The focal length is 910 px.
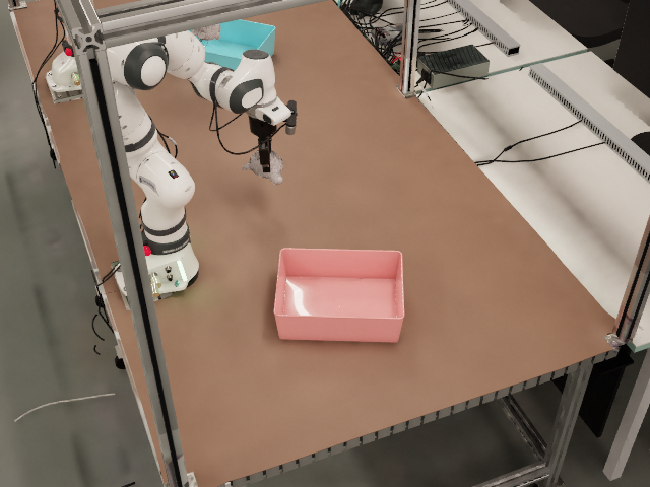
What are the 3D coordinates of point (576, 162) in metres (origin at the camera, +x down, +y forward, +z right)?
(-0.253, 2.875, 0.786)

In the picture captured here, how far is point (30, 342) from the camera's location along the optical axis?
3.298 m

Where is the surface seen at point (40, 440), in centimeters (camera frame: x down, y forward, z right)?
(65.3, 298.8, -94.1)

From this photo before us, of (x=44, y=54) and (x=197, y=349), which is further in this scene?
(x=44, y=54)

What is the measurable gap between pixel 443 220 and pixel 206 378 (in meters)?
0.862

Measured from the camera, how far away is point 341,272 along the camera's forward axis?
2.473 m

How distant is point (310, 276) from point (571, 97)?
1.186 m

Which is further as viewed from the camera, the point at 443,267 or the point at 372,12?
the point at 372,12

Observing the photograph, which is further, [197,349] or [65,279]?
[65,279]

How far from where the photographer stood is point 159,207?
2.231 metres

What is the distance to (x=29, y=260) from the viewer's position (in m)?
3.612

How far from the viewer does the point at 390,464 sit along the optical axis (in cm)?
292.6

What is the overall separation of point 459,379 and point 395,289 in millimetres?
333

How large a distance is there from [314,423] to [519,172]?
1136 mm

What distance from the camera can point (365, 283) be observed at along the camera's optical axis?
246.7cm

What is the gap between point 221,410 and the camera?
2.168m

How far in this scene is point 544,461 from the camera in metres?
2.723
